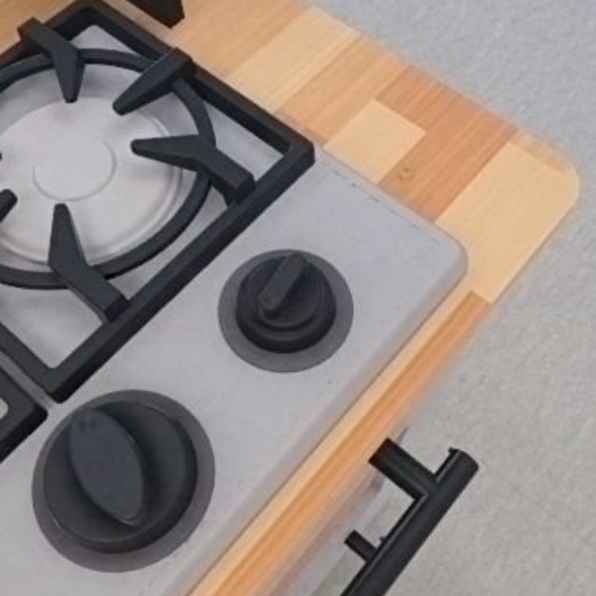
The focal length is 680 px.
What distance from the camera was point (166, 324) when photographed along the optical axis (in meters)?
0.242

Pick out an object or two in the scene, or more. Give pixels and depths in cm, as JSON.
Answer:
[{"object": "knob", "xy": [152, 466], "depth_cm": 20.7}]

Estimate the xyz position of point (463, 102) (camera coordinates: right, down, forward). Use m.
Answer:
(0.073, -0.086, 0.300)

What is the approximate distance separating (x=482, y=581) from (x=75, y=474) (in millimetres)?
609

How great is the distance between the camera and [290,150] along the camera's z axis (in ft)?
0.863

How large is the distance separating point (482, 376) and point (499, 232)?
1.846ft

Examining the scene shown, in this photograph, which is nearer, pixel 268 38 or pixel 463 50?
pixel 268 38

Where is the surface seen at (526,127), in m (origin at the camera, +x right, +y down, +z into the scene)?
(0.325, -0.242, 0.969)

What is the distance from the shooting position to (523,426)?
30.40 inches

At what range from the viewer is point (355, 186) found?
0.267 m

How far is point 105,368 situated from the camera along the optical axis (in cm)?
23.5

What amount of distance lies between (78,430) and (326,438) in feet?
0.269

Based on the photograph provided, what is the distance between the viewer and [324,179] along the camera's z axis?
26.9cm

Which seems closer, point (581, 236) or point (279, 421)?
point (279, 421)

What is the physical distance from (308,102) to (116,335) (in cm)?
13.8

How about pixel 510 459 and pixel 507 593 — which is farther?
pixel 510 459

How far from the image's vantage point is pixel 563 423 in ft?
2.535

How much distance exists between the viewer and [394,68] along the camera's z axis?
1.018 feet
